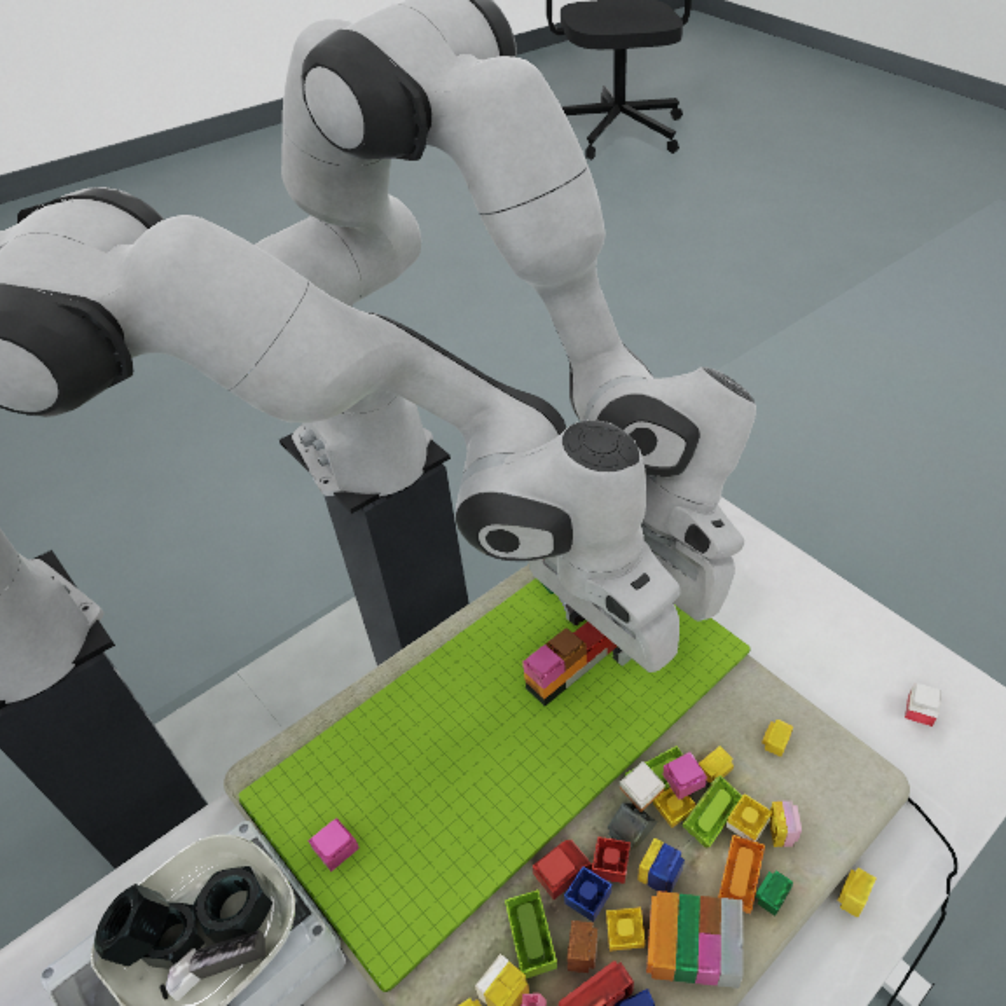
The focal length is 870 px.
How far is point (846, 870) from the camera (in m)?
0.844
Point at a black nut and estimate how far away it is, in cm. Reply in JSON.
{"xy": [254, 884], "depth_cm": 74.4}
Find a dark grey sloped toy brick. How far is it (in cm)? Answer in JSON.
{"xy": [624, 828], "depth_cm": 84.4}
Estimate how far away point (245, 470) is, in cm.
233.3
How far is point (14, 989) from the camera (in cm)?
79.4
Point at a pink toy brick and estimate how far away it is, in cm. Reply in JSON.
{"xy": [330, 851], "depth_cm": 81.0}
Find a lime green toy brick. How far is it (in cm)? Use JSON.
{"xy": [524, 910], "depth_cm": 78.3}
